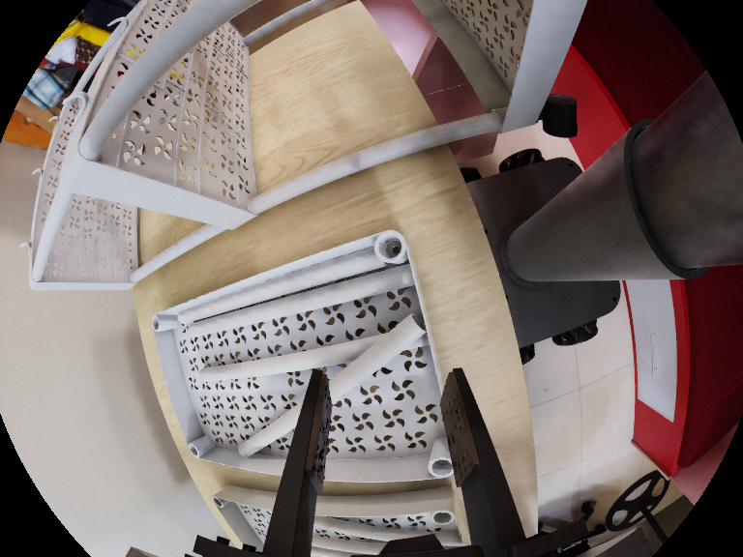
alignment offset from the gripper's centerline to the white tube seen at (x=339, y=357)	1.3 inches to the left, 2.2 inches down
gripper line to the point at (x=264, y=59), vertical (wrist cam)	9.7 inches up
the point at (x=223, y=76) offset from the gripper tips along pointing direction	8.9 inches
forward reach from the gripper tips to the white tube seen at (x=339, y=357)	3.1 inches
